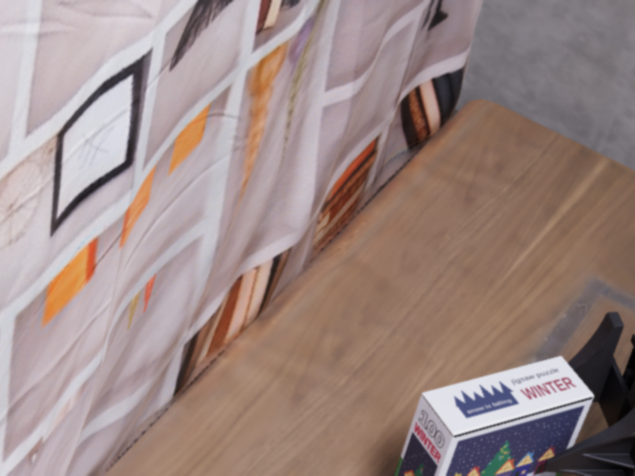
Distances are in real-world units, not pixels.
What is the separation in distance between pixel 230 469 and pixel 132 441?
3.99 inches

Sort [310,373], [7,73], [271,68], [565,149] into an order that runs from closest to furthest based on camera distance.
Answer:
[7,73] → [271,68] → [310,373] → [565,149]

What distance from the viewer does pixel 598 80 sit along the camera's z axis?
2.17 m

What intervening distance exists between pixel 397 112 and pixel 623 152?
0.965 feet

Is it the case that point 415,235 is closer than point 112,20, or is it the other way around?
point 112,20

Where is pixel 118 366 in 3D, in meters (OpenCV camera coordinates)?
(-0.170, 0.110, 1.598)

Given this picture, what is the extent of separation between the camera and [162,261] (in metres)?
1.57

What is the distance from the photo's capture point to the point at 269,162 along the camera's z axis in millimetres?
1720

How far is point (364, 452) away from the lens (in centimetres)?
175.6

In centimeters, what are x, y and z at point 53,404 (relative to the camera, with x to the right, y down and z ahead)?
(-19.9, 12.5, 140.7)

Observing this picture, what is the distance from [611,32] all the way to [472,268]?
0.34m

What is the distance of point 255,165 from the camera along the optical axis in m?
1.65

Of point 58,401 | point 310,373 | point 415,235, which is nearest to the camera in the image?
point 58,401

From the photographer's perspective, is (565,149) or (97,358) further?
(565,149)

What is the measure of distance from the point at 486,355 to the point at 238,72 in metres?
0.52

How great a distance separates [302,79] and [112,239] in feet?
1.30

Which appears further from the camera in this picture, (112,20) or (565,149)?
(565,149)

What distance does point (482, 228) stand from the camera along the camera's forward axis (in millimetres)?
2054

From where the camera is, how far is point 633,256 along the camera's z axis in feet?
6.80

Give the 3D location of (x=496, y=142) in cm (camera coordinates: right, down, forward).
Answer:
(20.9, -11.2, 218.4)

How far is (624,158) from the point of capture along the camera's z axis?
2.20 metres

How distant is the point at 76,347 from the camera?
1.40 meters

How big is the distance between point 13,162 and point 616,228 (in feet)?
3.54
